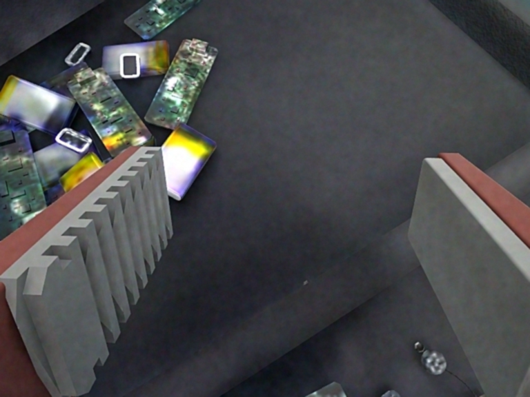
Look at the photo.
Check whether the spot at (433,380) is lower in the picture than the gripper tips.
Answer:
Yes.
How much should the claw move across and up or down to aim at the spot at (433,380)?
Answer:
Right 0.052 metres / down 0.081 metres.
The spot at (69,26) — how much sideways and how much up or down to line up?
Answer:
Left 0.119 metres / up 0.025 metres.
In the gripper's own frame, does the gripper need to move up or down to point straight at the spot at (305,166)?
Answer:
Down.
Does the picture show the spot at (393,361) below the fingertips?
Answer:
Yes.
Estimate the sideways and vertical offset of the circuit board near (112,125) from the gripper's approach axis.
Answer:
Left 0.076 metres / down 0.011 metres.
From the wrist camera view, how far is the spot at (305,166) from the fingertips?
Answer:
0.089 metres.
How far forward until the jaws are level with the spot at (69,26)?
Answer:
0.143 metres.
